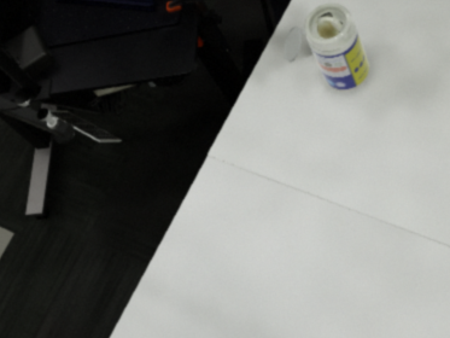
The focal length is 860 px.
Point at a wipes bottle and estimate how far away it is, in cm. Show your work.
Location: (337, 63)
Endpoints: (320, 71), (365, 52)
Apparent size = √((365 - 320)² + (71 - 52)²) = 49 px
Real size ≈ 10.9 cm
Depth = focal length · real size / apparent size = 860 · 10.9 / 49 = 191.3 cm
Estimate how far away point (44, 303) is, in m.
2.91
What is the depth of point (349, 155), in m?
1.94
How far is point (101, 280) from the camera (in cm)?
286.8
